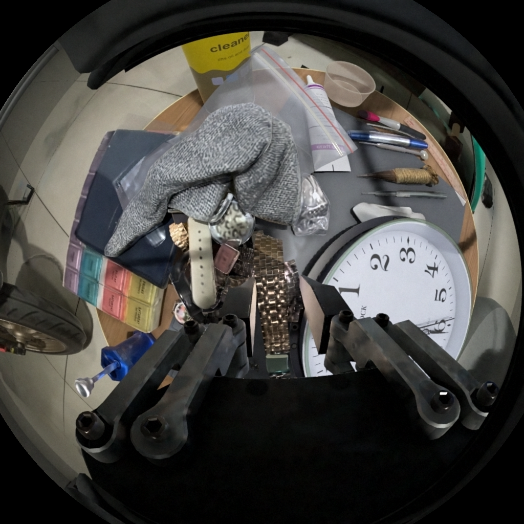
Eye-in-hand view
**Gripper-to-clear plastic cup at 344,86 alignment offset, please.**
Right by 4.1 in / up by 9.0 in.

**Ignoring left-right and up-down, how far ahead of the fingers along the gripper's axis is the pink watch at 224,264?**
1.5 in.

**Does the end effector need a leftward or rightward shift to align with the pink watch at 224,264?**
Left.

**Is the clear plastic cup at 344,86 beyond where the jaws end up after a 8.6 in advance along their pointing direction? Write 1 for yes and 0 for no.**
0

